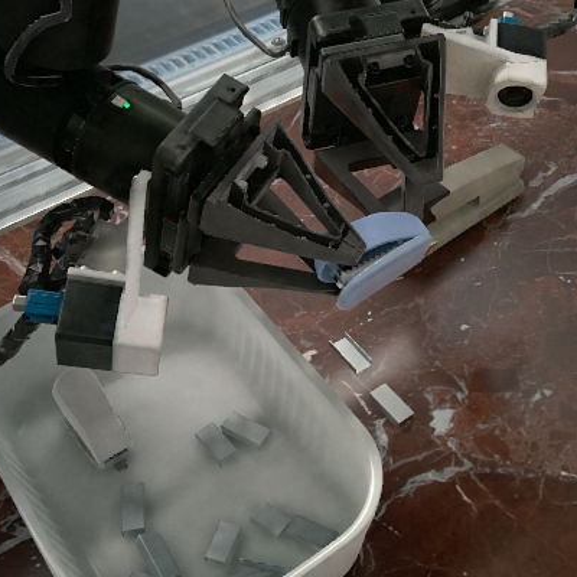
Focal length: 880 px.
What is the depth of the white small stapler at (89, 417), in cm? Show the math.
True size ≈ 6.6 cm
Endpoints: (64, 372), (121, 471)
Size in pixels = √((121 − 64)² + (471 − 372)²) = 114 px
Depth = focal length × true size ÷ size in pixels = 880 × 6.6 ÷ 114 = 50.9 cm
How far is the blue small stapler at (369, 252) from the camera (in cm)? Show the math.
True size ≈ 5.8 cm
Endpoints: (327, 282), (418, 219)
Size in pixels = √((418 − 327)² + (282 − 219)²) = 111 px
Depth = focal length × true size ÷ size in pixels = 880 × 5.8 ÷ 111 = 46.0 cm
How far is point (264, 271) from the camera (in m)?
0.46
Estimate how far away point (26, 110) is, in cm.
43.1
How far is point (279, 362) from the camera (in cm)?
51.9
